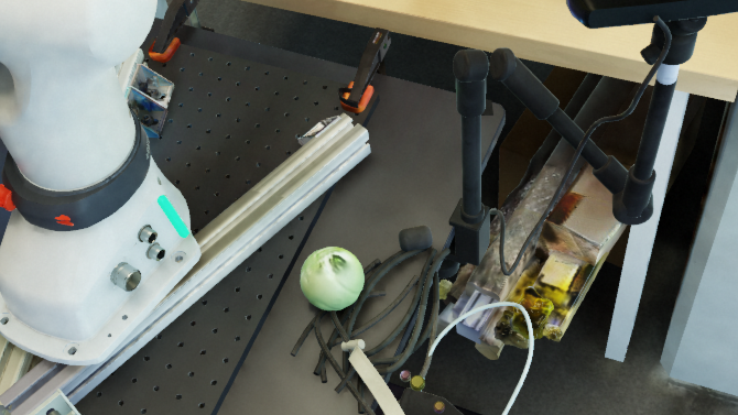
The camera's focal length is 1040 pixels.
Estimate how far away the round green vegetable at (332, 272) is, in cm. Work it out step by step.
True size ~ 6.2 cm
Edge pixels: (332, 246), (332, 310)
Apparent size = 310 - 246 = 64 px
Distance = focal length * true size / apparent size = 1040 * 6.2 / 64 = 100.8 cm
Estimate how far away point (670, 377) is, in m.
1.745
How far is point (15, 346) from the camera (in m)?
1.002
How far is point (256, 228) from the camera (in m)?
1.056
